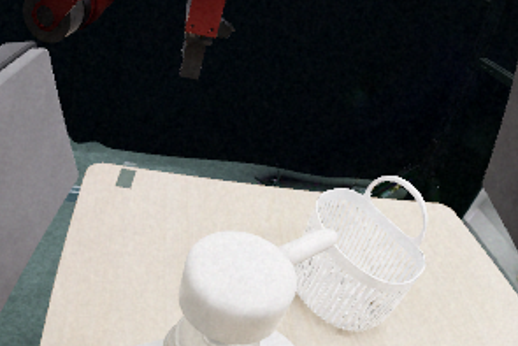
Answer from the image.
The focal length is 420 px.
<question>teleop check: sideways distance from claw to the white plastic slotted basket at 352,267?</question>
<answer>right by 0.072 metres</answer>
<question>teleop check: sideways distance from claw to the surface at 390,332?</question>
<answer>right by 0.133 metres</answer>
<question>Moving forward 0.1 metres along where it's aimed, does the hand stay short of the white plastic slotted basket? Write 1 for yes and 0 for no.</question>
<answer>1</answer>
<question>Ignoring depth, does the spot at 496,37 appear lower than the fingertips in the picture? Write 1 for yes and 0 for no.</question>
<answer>0</answer>
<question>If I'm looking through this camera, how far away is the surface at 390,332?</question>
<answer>~0.392 metres</answer>
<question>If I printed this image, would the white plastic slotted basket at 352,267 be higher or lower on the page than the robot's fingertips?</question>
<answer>lower</answer>
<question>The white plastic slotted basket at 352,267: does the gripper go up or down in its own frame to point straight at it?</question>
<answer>down</answer>
